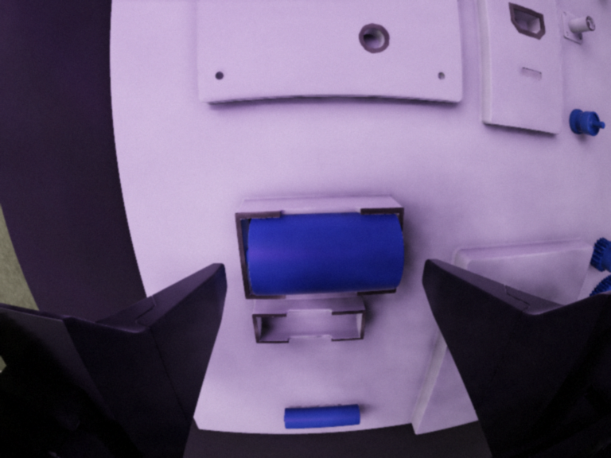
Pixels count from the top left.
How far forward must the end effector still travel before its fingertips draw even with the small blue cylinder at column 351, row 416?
Approximately 0.02 m.
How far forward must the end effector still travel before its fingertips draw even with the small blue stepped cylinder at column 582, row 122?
Approximately 0.02 m.
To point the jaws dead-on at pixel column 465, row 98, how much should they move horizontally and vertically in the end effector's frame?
Right by 0.07 m, up by 0.07 m.
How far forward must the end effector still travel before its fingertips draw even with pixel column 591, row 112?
Approximately 0.02 m.
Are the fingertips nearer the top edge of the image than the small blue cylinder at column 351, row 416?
Yes.
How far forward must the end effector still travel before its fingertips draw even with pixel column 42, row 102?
Approximately 0.04 m.
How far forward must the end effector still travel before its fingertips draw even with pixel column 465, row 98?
Approximately 0.03 m.
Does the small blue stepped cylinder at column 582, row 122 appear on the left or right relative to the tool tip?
Right.
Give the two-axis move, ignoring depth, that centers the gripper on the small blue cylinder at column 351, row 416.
Right by 0.02 m, down by 0.12 m.
